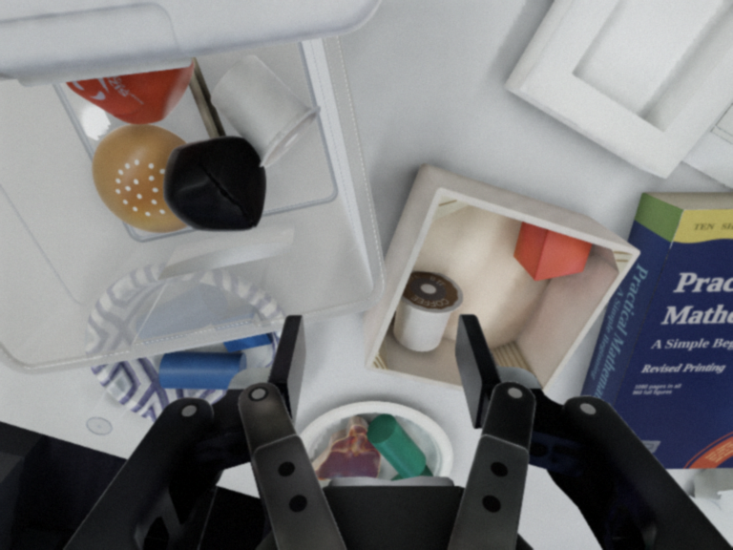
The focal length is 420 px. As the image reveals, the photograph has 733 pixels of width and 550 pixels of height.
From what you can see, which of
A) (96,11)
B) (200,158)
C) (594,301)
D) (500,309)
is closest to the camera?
(96,11)

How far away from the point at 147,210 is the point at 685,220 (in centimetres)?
33.7

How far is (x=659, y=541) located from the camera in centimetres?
8.6

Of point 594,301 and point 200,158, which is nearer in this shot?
point 200,158

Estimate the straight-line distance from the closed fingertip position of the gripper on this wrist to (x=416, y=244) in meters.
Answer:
0.087

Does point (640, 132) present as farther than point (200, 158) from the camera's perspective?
Yes

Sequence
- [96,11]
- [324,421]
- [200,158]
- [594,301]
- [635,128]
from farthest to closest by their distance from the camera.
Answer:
[324,421]
[594,301]
[635,128]
[200,158]
[96,11]

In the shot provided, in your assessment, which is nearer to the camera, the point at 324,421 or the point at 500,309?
the point at 500,309

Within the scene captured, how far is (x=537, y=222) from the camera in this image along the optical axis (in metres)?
0.242

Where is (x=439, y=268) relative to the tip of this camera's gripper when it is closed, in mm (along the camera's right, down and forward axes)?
(49, -26, 147)

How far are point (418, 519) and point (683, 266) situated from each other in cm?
27.7

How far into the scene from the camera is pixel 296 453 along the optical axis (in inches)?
3.96

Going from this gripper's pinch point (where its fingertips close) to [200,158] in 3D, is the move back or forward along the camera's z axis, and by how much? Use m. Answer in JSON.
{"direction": "forward", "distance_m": 0.051}

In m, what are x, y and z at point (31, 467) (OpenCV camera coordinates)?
(-1.109, 0.638, 1.407)

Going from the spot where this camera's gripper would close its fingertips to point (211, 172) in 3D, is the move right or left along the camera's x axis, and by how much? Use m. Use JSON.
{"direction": "left", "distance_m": 0.087}

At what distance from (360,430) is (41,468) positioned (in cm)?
167.4

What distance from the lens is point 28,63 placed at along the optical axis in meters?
0.138

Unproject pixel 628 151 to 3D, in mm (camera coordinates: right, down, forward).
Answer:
(159, -75, 257)

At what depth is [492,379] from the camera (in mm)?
131

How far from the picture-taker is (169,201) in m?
0.229

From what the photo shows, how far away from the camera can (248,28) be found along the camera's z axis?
5.35 inches

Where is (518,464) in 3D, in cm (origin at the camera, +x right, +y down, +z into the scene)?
(3.5, 4.4, 9.8)

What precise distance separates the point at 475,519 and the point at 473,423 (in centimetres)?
5.6

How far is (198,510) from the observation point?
128.5 cm

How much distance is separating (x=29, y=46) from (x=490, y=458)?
183 mm

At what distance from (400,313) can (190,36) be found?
0.702 feet

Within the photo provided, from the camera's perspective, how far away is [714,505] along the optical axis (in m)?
0.462
